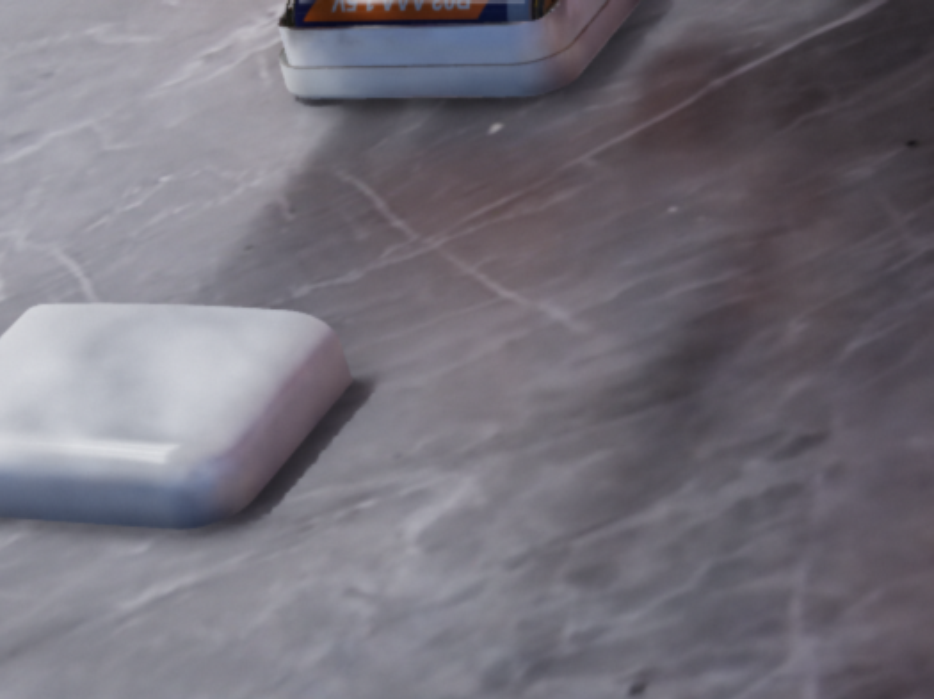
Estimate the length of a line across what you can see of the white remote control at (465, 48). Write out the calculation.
True size ≈ 5.2 cm
Edge pixels: (282, 48), (601, 48)
Size in pixels = 601 − 282 = 319 px
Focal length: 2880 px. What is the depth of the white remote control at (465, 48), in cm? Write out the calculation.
Distance = focal length × true size / size in pixels = 2880 × 5.2 / 319 = 46.9 cm
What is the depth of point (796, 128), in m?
0.410
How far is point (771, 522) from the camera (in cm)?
32.6
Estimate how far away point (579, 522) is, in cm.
33.7
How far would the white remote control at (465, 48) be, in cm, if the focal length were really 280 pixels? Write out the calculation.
Distance = focal length × true size / size in pixels = 280 × 5.2 / 319 = 4.6 cm
